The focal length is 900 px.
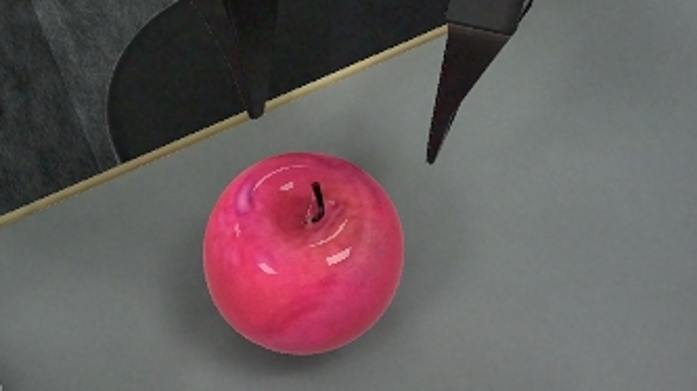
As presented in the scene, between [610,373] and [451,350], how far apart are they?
2.54 inches

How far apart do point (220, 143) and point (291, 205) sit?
107mm

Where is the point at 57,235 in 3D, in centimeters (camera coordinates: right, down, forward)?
(-13.8, 1.9, 41.8)

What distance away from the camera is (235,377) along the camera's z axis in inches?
15.01

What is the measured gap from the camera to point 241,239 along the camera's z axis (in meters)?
0.340

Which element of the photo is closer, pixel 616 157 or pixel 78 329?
pixel 78 329

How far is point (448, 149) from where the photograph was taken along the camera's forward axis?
44.8cm

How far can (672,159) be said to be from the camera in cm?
44.6

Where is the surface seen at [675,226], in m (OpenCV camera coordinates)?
(0.148, 0.014, 0.425)

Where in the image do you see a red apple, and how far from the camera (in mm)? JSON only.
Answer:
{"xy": [319, 283], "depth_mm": 335}

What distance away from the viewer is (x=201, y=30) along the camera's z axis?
127.2 centimetres

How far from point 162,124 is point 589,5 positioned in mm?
772

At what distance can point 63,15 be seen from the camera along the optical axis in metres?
1.587

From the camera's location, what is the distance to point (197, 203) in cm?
42.9

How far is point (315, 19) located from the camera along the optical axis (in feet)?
4.213

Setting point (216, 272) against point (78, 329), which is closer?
point (216, 272)

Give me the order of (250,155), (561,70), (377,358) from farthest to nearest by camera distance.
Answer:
(561,70) > (250,155) > (377,358)

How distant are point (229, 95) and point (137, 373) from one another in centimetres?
85.3
